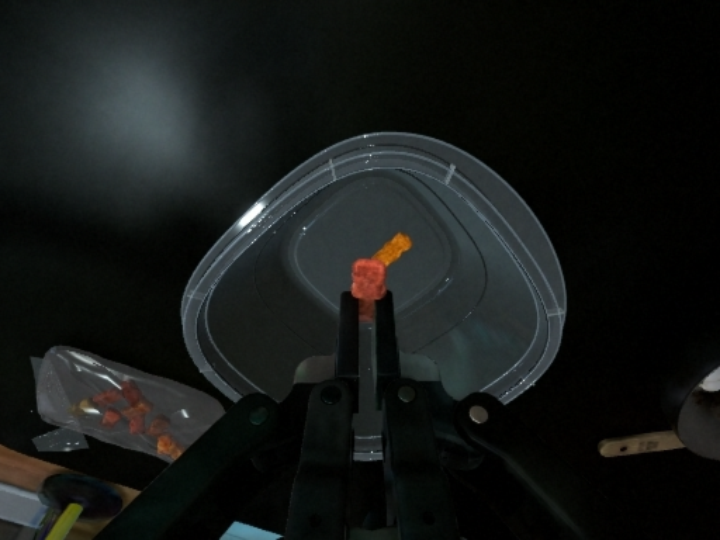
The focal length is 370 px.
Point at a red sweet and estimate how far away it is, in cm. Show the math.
Location: (374, 287)
Endpoints: (351, 290), (386, 290)
Size in pixels = 386 - 351 = 35 px
Actual size: about 1.2 cm
Depth = focal length * actual size / size in pixels = 370 * 1.2 / 35 = 12.7 cm
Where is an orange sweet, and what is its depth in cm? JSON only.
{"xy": [393, 249], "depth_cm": 23.3}
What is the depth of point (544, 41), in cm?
18.7
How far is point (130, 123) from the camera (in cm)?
20.6
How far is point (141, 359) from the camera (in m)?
0.291
